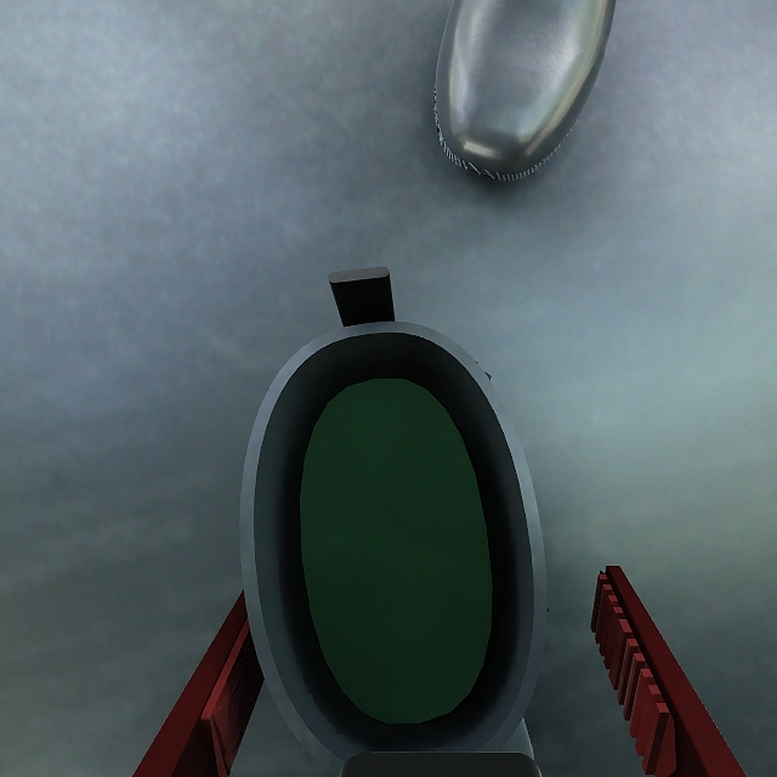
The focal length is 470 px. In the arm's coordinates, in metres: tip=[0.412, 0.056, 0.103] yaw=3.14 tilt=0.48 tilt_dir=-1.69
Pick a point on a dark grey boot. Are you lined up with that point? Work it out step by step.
Dark grey boot: pixel (494, 106)
Going straight down, the gripper lands at: (427, 539)
Gap right in the image ~ 0.030 m
Gap up in the image ~ 0.202 m
Image right, in the arm's axes = (cos(yaw), sin(yaw)) = (cos(3.14), sin(3.14)) = (-1.000, 0.002)
Image up, in the arm's axes = (-sin(yaw), cos(yaw)) = (-0.002, -1.000)
Move = gap right * image right + gap up * image up = 0.030 * (-1.000, 0.002) + 0.202 * (-0.002, -1.000) = (-0.030, -0.202) m
Target = tip + move = (0.412, 0.056) + (-0.030, -0.202) = (0.382, -0.146) m
Length of the move = sqrt((-0.030)**2 + (-0.202)**2) = 0.204 m
Lined up (within 0.02 m)? 0.204 >= 0.02, so no
